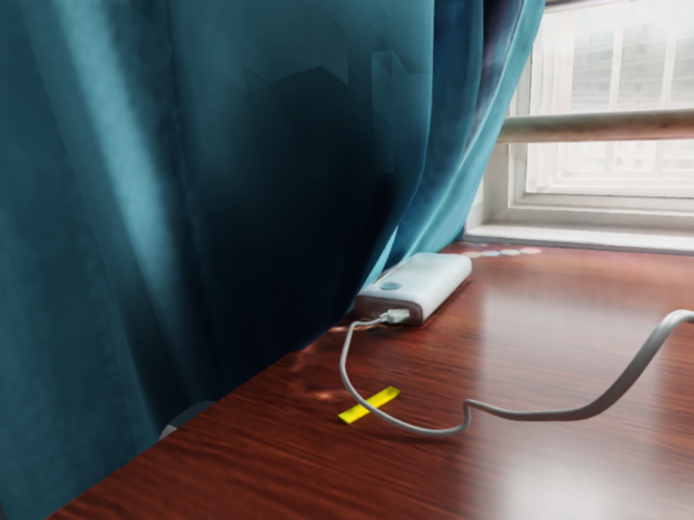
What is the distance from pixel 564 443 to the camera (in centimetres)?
28.4

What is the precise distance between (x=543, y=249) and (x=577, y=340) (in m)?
0.27

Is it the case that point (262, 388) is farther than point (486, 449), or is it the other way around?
point (262, 388)

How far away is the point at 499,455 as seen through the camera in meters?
0.28

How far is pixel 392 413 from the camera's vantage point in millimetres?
322

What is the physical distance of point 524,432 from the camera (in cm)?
29.5

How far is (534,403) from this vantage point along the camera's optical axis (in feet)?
1.06

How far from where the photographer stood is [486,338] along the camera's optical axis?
16.39 inches

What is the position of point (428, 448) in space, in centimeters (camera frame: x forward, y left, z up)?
(28.8, -4.6, -10.8)

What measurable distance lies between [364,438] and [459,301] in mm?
231

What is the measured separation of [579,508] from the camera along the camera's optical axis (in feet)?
0.78

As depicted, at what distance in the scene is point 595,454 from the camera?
27.3cm

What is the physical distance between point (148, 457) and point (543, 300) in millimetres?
369

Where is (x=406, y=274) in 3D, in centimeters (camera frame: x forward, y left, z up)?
(51.4, -6.1, -1.5)

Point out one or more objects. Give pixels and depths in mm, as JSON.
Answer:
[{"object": "long rail", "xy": [525, 128], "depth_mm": 651}, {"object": "white power bank", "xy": [418, 283], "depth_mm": 485}]

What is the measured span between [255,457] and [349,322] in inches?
7.71

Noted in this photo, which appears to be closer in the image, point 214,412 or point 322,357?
point 214,412

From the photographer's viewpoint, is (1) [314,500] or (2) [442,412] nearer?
(1) [314,500]
